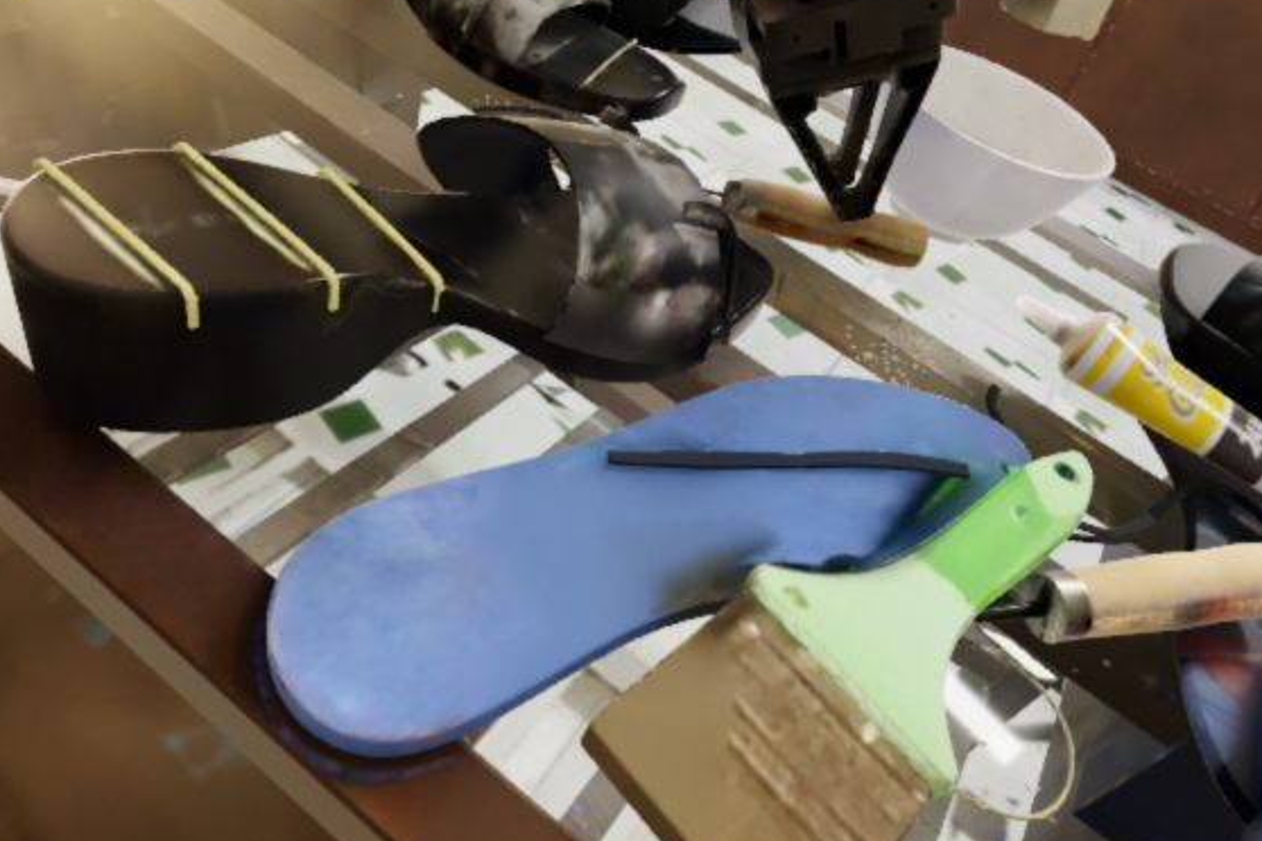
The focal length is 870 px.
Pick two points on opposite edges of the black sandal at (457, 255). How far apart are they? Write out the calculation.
Real size: about 18.4 cm
Endpoints: (18, 306), (734, 224)
Apparent size = sqrt((734 - 18)^2 + (306 - 224)^2) = 721 px
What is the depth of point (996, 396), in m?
0.34
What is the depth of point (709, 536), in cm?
23.8
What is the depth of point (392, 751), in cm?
17.8
